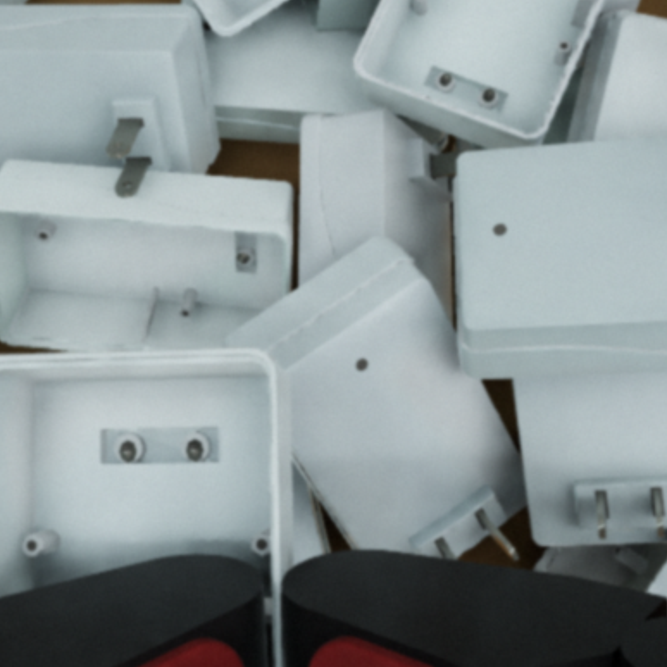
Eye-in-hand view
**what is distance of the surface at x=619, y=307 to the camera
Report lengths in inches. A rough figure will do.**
10 inches

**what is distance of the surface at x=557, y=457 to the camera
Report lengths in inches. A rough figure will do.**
11 inches

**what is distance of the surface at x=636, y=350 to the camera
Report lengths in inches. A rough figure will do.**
11 inches

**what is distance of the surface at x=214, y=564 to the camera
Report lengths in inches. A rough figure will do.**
8 inches

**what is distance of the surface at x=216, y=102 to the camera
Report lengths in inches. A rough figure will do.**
14 inches

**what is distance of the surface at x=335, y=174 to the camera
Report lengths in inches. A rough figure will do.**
12 inches

